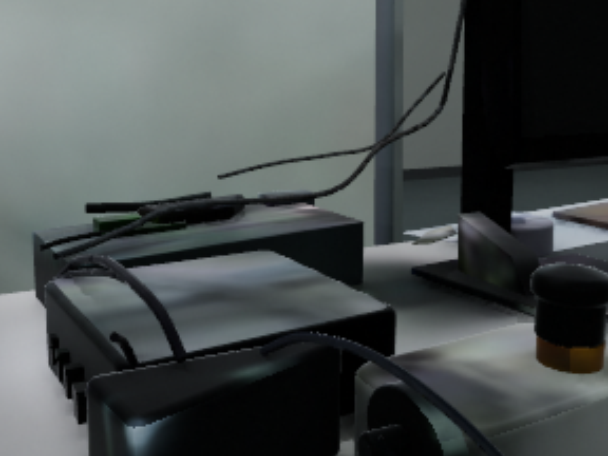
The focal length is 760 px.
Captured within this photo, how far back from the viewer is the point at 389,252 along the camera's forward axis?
69.4 cm

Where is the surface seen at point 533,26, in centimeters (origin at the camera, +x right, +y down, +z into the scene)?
(14.6, -12.9, 48.1)

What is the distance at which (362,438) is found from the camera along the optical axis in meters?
0.291

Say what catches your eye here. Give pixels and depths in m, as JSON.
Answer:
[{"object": "power brick", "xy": [235, 429], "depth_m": 0.295}]

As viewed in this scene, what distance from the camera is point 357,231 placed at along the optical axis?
1.916ft

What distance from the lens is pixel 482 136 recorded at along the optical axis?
1.982 ft

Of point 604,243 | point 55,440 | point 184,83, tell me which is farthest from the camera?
point 184,83

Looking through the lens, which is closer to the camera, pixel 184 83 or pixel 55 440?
pixel 55 440

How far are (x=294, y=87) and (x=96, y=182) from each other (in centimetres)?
40.3

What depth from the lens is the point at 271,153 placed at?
1.047m

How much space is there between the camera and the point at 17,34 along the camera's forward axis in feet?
4.073

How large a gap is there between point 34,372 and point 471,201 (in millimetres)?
363

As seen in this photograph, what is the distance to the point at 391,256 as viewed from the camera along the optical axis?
68.0cm

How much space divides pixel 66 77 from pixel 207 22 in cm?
29.6

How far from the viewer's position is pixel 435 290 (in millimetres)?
586

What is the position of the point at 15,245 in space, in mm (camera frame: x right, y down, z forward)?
(-513, 30, 1341)

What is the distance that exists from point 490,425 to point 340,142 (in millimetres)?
732
